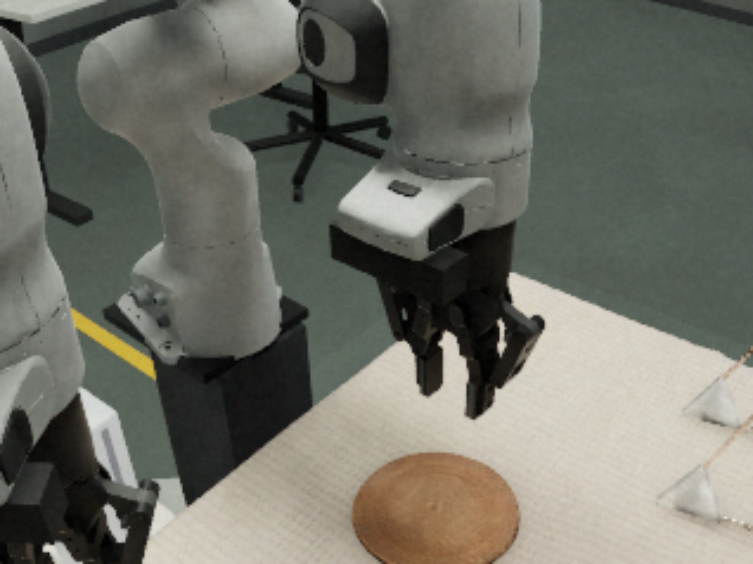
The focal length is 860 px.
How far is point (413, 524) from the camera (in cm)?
77.7
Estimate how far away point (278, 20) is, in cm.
81.9
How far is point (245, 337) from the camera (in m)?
0.952
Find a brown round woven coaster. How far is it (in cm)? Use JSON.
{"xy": [422, 517], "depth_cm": 78.5}
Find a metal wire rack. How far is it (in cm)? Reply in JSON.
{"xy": [709, 404], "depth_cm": 91.2}
